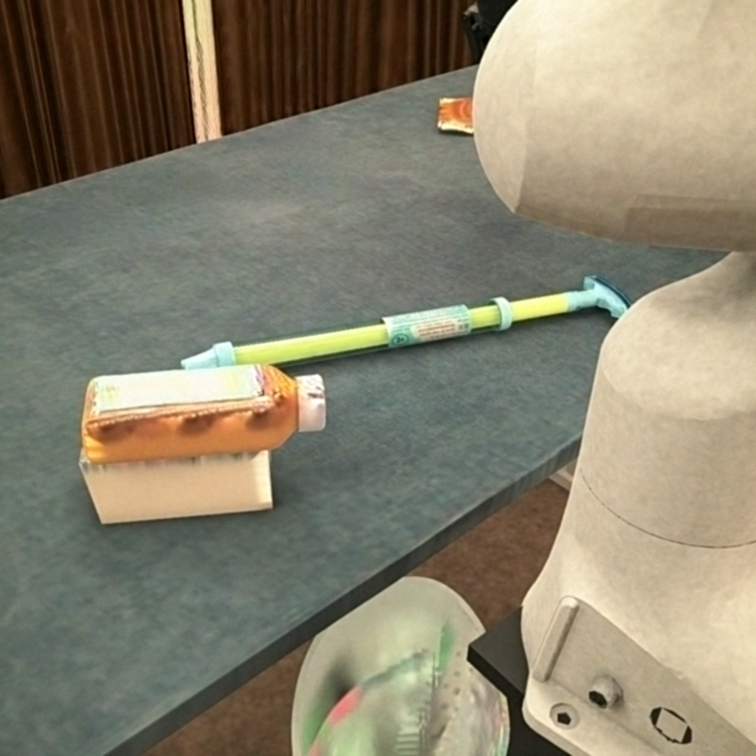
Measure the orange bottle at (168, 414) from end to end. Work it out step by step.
Physical size ≈ 14.1 cm
Edge pixels: (82, 422), (298, 404)
Apparent size = √((298 − 82)² + (422 − 404)²) = 217 px
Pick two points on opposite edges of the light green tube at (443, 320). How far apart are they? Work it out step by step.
Physical size ≈ 41.7 cm
Edge pixels: (188, 358), (625, 294)
Apparent size = √((625 − 188)² + (358 − 294)²) = 442 px
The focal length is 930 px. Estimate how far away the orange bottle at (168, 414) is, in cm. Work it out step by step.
Distance from the camera = focal length × physical size / apparent size = 930 × 14.1 / 217 = 60.4 cm
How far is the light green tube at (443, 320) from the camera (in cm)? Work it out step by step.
Distance from the camera = focal length × physical size / apparent size = 930 × 41.7 / 442 = 87.7 cm
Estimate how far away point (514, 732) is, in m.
1.181
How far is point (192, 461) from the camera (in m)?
0.634
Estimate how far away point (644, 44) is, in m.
0.332
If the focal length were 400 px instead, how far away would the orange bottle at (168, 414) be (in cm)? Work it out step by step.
Distance from the camera = focal length × physical size / apparent size = 400 × 14.1 / 217 = 26.0 cm
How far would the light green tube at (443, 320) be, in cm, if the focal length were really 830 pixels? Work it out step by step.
Distance from the camera = focal length × physical size / apparent size = 830 × 41.7 / 442 = 78.3 cm
